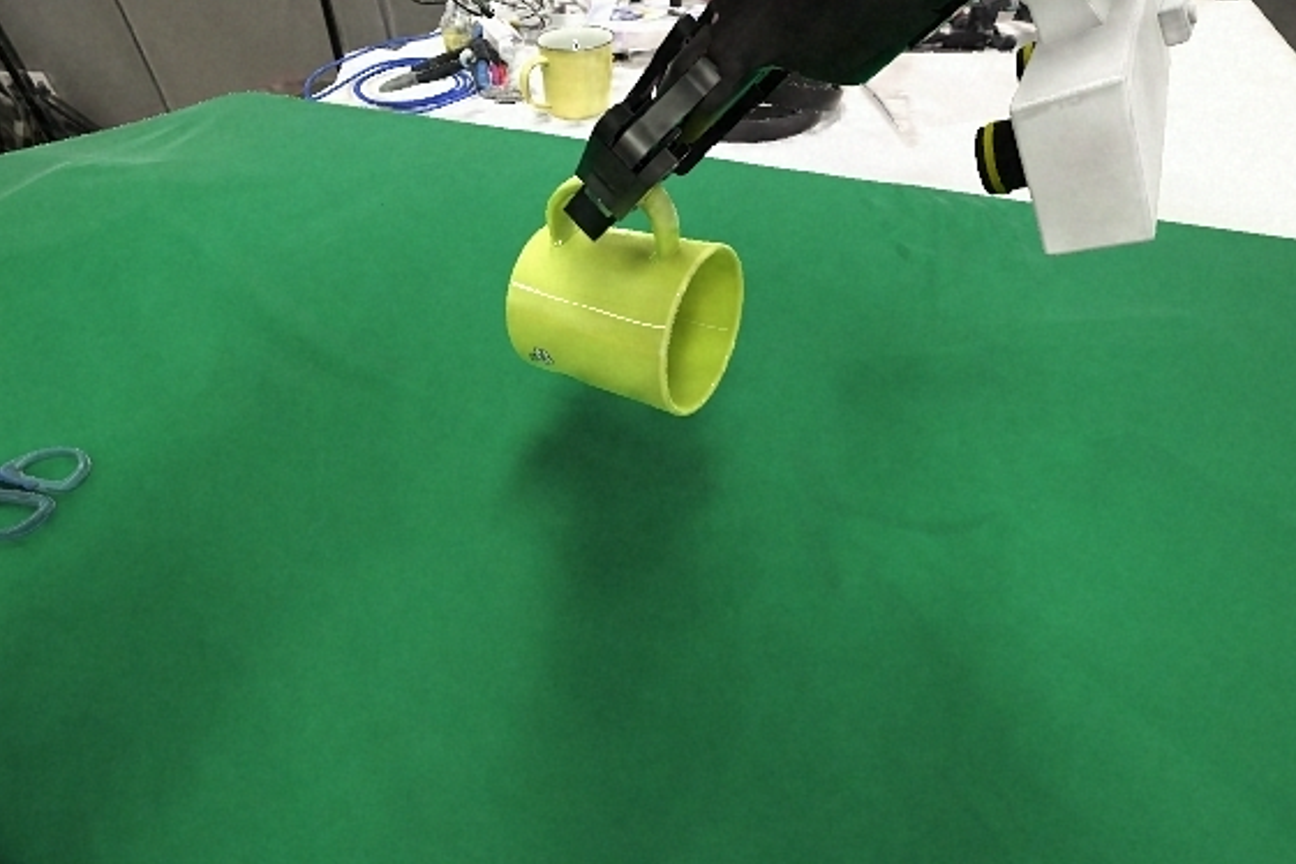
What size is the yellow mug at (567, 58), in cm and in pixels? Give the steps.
Actual size ≈ 12.4 cm
Edges: (567, 25), (567, 120)
Apparent size = 120 - 25 = 95 px
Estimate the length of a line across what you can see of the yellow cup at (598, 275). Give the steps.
Actual size ≈ 12.2 cm
Edges: (522, 249), (739, 325)
Apparent size = sqrt((739 - 522)^2 + (325 - 249)^2) = 230 px
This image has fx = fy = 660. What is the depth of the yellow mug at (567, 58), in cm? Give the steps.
Distance = focal length * actual size / apparent size = 660 * 12.4 / 95 = 86.1 cm
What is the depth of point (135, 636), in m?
0.326
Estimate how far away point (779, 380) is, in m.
0.428
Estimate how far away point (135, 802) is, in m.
0.273
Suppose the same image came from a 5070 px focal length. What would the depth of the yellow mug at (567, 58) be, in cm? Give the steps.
Distance = focal length * actual size / apparent size = 5070 * 12.4 / 95 = 661.8 cm
